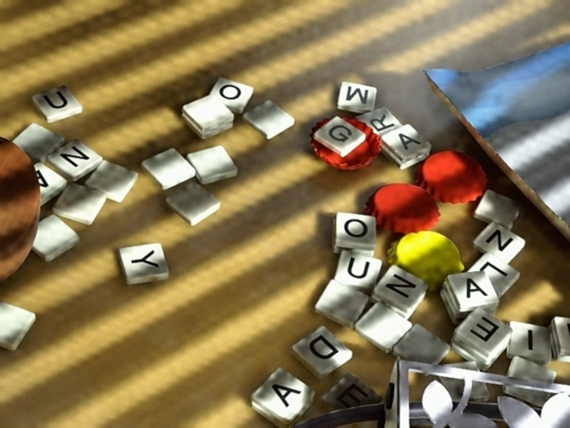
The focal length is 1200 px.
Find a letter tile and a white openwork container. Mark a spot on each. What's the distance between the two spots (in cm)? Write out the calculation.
Letter tile: pixel (320, 351), depth ≈ 49.5 cm
White openwork container: pixel (552, 417), depth ≈ 44.5 cm
Offset in the image plane ≈ 8.6 cm
Depth offset = 49.5 - 44.5 = 5.0 cm
Total distance = sqrt(offset in the image plane^2 + depth offset^2) = sqrt(8.6^2 + 5.0^2) = 9.9 cm
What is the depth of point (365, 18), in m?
0.666
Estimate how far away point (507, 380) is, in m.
0.455
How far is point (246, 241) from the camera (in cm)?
53.9
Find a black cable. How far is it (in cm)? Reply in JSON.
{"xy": [358, 414], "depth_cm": 46.5}
